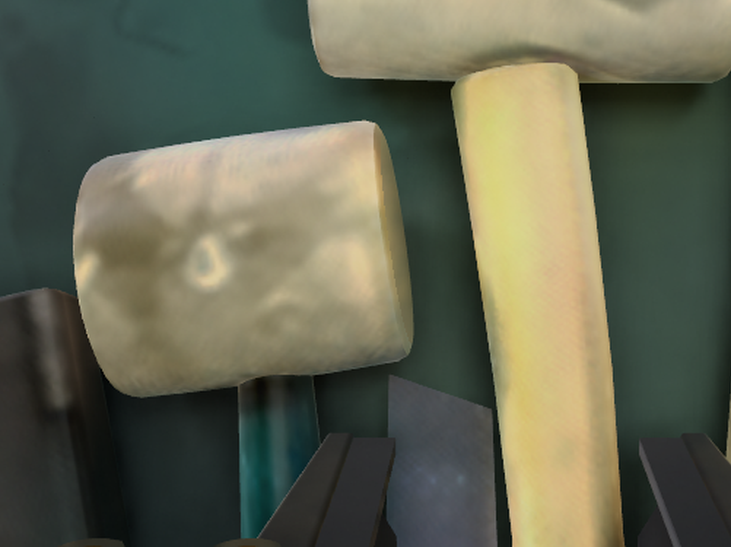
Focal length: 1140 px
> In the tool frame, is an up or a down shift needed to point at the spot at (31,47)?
up
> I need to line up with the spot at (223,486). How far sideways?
6.0 centimetres to the left
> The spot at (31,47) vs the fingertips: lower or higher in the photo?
higher
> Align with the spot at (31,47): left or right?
left
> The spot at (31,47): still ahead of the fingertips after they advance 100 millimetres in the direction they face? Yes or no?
no
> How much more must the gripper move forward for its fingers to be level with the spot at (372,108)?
5.4 centimetres
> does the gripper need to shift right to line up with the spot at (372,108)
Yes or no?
no
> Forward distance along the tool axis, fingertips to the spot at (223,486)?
2.6 centimetres
